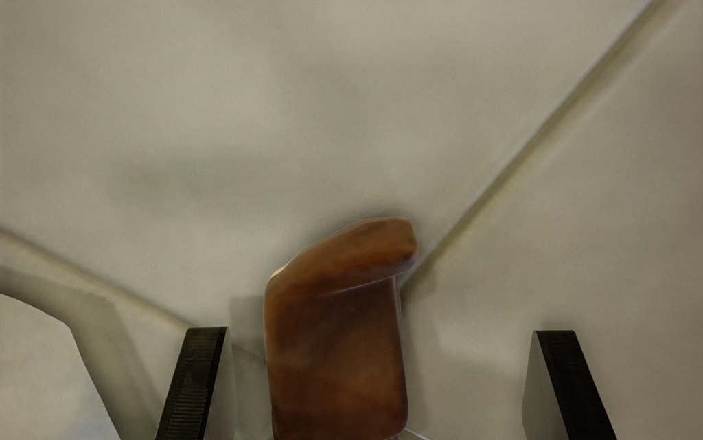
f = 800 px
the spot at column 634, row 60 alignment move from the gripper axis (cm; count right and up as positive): (4.0, 5.2)
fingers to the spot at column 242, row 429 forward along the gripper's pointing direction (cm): 0.9
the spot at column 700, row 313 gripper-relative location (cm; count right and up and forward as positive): (6.3, 0.1, 1.2)
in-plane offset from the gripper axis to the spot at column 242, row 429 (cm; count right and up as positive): (-2.8, -2.8)
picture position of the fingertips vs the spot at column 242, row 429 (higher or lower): higher
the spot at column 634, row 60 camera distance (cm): 12.9
